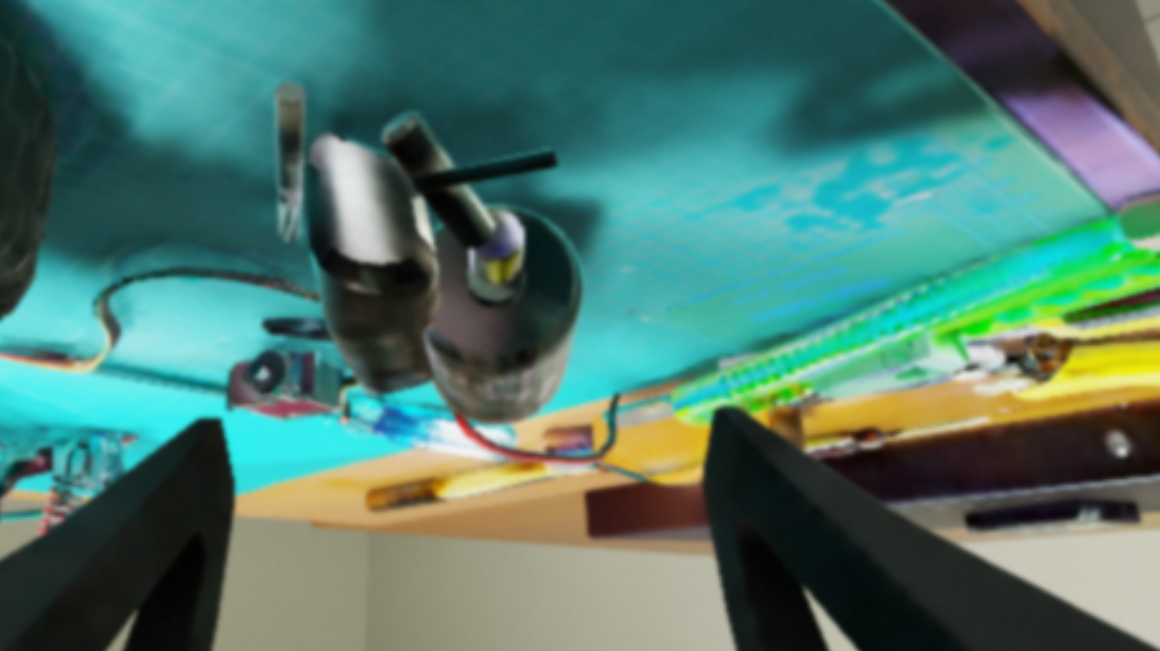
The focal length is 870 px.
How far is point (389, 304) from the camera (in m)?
0.13
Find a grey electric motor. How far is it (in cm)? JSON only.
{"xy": [485, 334], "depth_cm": 14.0}
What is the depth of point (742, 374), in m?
0.23
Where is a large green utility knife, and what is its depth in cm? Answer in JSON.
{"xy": [1131, 243], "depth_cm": 15.9}
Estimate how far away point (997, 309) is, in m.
0.18
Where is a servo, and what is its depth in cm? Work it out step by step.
Location: (283, 389)
Edge pixels: (227, 381), (345, 388)
Size in pixels = sqrt((345 - 227)**2 + (388 - 381)**2) = 118 px
Real size ~ 3.1 cm
Distance from the camera = focal length * real size / size in pixels = 870 * 3.1 / 118 = 22.9 cm
